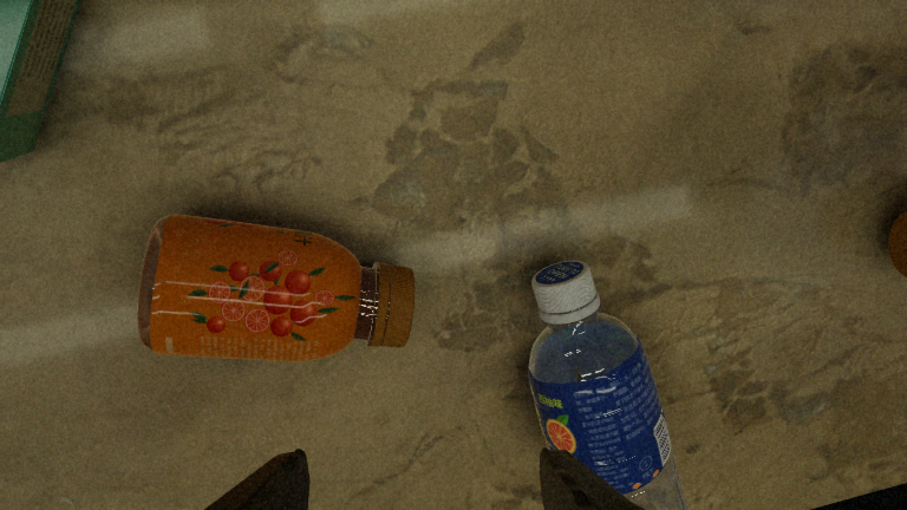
**What length does the orange plastic bottle @ (234, 276) have in inches? Format: JSON**
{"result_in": 4.1}

**How wide does the hand have to open to take the orange plastic bottle @ (234, 276) in inches? Format: JSON**
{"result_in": 2.4}

**Report the depth value at the orange plastic bottle @ (234, 276). Report lengths in inches. Format: JSON**
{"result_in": 11.4}

